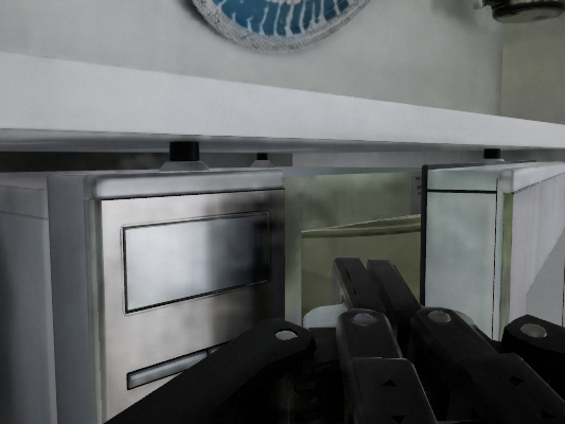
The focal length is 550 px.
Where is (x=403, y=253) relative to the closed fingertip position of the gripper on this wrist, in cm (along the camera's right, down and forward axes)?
(11.2, 2.4, 44.8)

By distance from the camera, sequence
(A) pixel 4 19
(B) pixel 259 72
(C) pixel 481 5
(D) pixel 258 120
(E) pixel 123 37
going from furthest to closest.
(C) pixel 481 5, (B) pixel 259 72, (E) pixel 123 37, (A) pixel 4 19, (D) pixel 258 120

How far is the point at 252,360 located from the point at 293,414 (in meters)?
0.018

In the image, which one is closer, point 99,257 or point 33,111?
point 33,111

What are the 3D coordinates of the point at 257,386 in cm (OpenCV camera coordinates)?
(-0.5, 3.2, 10.2)

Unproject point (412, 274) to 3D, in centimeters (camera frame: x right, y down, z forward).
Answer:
(14.2, 6.8, 61.0)

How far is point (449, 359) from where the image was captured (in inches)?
4.19

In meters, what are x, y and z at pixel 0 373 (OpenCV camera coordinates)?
(-0.122, 0.070, 0.235)

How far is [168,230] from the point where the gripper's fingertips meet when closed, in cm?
6.6

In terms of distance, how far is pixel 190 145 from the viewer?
0.796 feet

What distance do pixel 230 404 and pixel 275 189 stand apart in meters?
0.139

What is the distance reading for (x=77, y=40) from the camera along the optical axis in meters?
0.538

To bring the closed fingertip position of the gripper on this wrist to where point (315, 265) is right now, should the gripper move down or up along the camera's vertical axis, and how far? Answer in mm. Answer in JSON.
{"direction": "down", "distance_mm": 45}

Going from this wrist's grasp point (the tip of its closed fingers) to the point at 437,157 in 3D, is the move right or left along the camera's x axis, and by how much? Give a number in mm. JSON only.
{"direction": "right", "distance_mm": 154}

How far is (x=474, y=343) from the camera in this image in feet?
0.367

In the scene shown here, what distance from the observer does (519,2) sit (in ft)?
3.344

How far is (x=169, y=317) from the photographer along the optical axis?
0.630 ft

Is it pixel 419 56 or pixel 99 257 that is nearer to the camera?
pixel 99 257

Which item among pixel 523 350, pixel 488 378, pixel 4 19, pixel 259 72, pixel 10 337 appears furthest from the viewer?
pixel 259 72

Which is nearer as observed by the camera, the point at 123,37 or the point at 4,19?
the point at 4,19

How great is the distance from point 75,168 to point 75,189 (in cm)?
39.0

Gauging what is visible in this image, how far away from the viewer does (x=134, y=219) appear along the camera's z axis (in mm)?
179

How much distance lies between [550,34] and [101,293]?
1.329 m

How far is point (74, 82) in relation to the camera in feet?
0.487

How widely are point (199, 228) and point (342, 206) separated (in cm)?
13.1

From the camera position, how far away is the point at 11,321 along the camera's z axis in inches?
8.74

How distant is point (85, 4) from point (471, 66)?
90.1 centimetres
